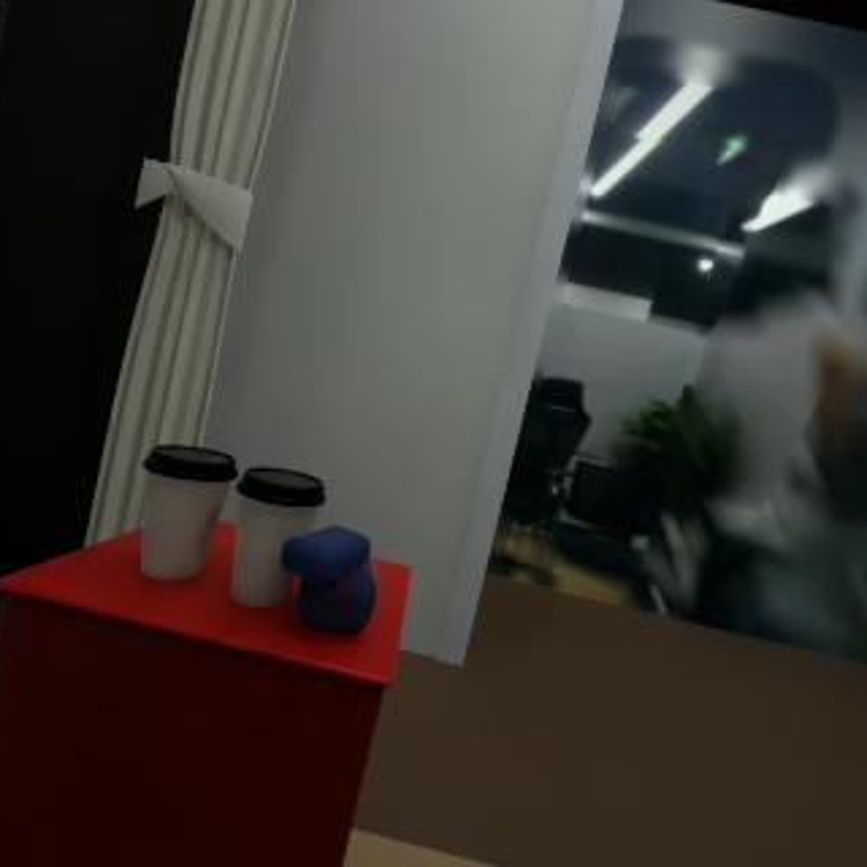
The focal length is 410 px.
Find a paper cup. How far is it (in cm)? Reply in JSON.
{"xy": [269, 499], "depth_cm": 35.2}
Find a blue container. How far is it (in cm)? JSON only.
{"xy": [321, 556], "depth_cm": 31.8}
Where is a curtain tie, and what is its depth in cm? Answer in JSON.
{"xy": [155, 177], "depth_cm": 96.7}
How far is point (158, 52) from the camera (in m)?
0.94
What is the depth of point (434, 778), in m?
0.96
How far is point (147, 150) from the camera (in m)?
0.97
